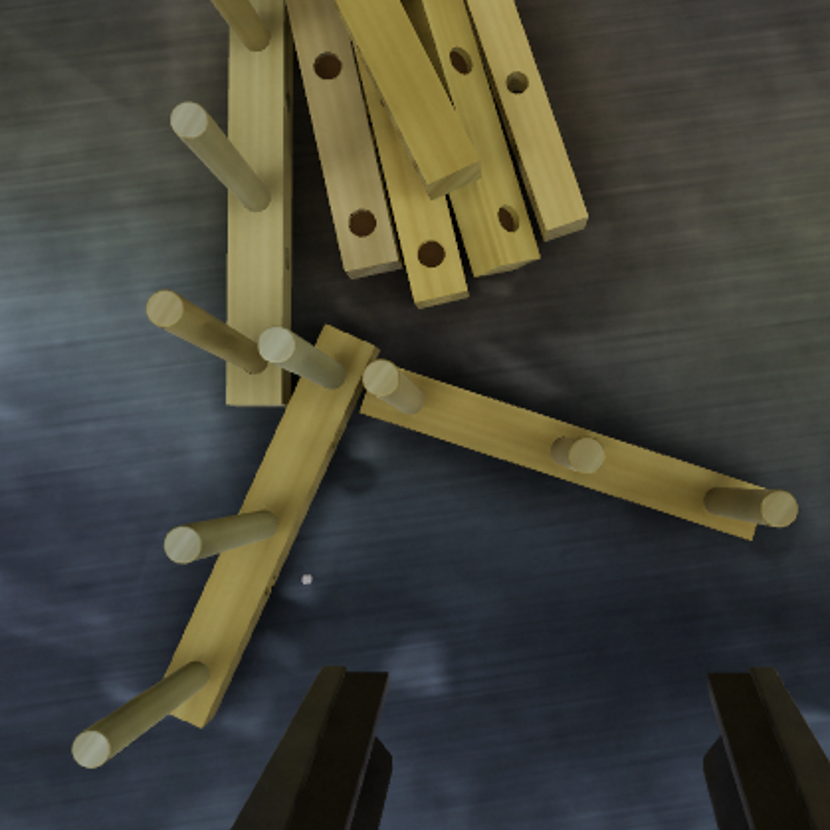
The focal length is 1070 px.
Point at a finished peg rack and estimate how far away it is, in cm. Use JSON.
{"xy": [448, 409], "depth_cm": 35.0}
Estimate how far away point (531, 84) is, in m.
0.350
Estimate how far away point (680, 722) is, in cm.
36.3
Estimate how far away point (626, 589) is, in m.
0.364
